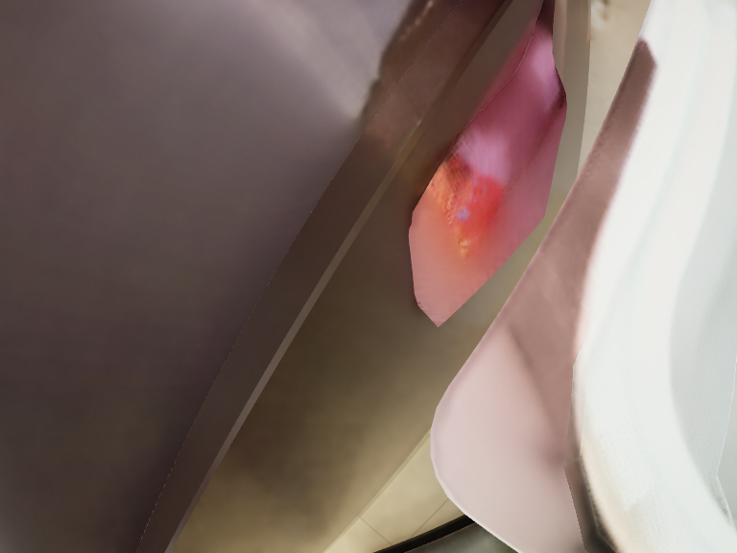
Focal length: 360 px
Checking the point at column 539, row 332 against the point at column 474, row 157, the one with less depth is the point at column 539, row 332.
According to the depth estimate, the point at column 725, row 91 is 7.6 centimeters from the camera.
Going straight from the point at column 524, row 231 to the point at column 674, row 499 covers 24.0 centimeters.
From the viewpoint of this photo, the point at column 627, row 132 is 9.0 centimeters away.
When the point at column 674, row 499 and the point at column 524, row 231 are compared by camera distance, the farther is the point at column 524, row 231.
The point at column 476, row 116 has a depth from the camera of 21.4 centimeters.
